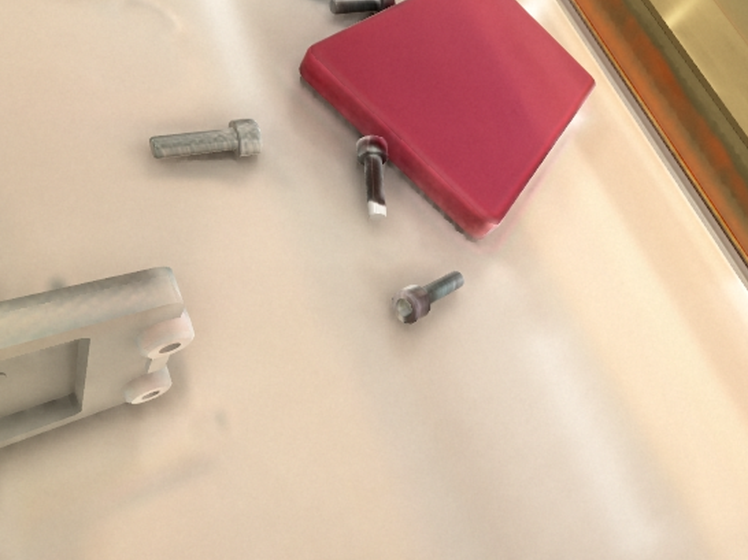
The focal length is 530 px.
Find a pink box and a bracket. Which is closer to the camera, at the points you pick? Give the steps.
Pink box: pixel (504, 112), depth ~ 20.7 cm
Bracket: pixel (129, 345), depth ~ 8.1 cm
Compare the depths: 8.1 < 20.7
Answer: bracket
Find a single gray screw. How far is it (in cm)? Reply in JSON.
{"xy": [225, 138], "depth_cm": 14.0}
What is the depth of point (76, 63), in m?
0.135
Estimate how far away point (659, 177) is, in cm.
28.0
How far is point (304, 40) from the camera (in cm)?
18.5
